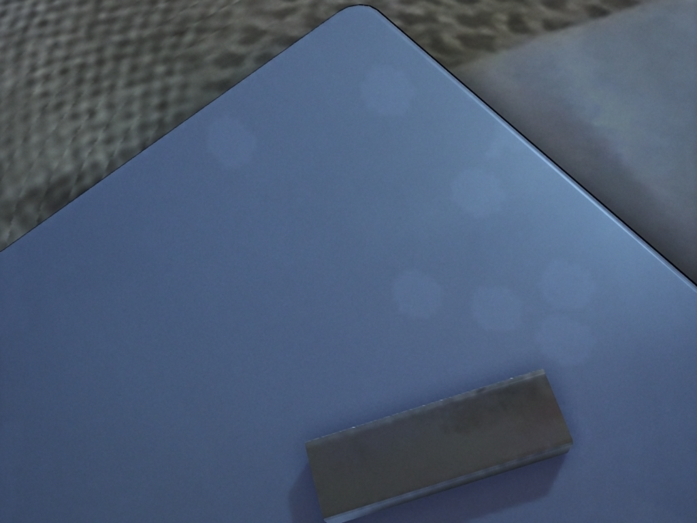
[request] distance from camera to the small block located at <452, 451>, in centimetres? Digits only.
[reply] 18.4
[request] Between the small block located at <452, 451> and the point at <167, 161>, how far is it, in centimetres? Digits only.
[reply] 13.6
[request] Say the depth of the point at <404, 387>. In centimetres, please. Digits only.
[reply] 20.7
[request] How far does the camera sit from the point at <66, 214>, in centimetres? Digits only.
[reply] 24.7
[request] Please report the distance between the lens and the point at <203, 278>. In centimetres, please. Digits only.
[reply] 23.0
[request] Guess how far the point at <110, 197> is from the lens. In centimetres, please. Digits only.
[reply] 24.8
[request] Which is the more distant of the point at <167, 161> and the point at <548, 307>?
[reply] point at <167, 161>
